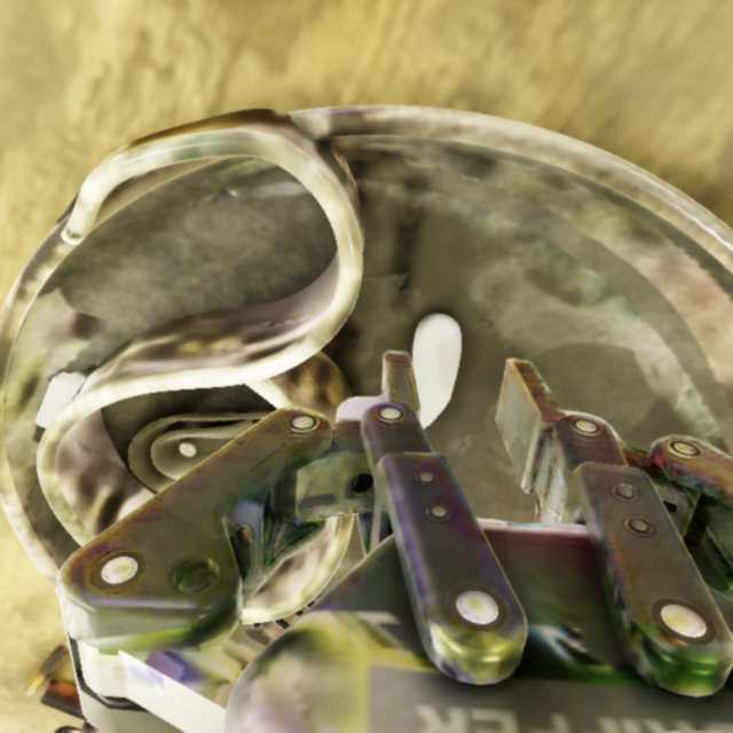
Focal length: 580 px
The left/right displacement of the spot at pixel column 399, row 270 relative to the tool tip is 15mm left.
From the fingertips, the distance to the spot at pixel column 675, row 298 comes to 68mm.
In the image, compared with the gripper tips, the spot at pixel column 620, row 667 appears lower.
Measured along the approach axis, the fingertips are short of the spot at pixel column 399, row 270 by 23mm.
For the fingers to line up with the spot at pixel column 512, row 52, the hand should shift 15mm right.
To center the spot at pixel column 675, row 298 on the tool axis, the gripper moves 63mm right and 25mm up.
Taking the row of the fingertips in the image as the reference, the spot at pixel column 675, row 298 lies above it.
